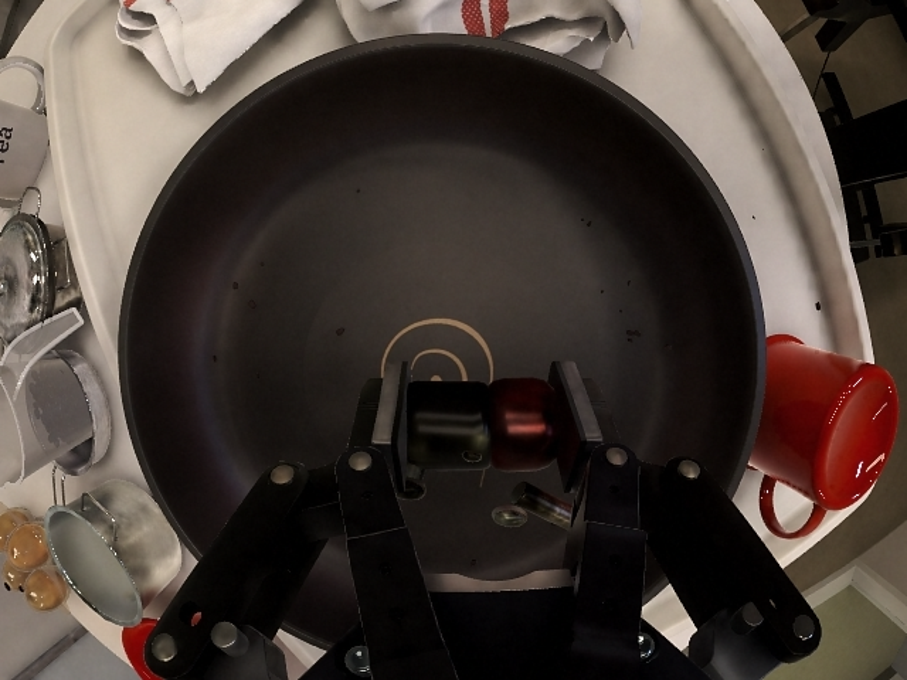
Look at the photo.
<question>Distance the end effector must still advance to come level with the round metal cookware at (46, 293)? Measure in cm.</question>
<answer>5.9</answer>
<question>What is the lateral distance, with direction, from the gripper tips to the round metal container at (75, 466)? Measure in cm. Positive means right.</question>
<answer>-30.2</answer>
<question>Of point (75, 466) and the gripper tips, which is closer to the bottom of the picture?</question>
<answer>Point (75, 466).</answer>
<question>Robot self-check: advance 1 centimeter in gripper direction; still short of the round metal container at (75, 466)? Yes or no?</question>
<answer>Yes.</answer>
